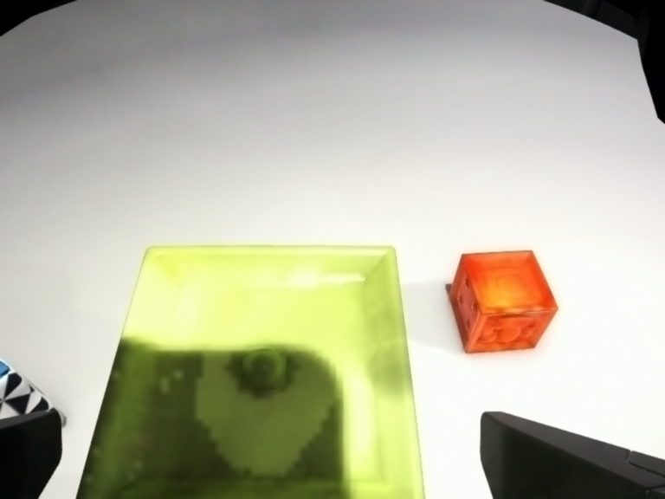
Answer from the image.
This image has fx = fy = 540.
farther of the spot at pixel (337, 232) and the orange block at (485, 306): The spot at pixel (337, 232)
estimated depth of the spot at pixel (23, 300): 43.3 centimetres
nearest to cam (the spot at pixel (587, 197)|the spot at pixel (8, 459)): The spot at pixel (8, 459)
